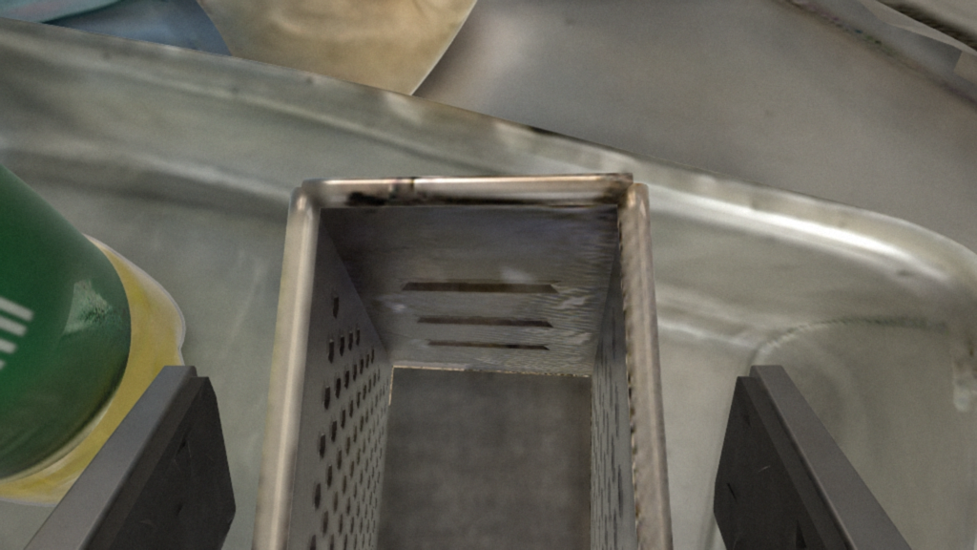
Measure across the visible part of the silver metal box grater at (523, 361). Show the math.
Physical size ≈ 3.9 cm
Edge pixels: (272, 361), (659, 361)
Apparent size = 659 - 272 = 387 px
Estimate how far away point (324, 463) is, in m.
0.104
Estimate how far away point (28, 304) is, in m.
0.145
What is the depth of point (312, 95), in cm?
19.4
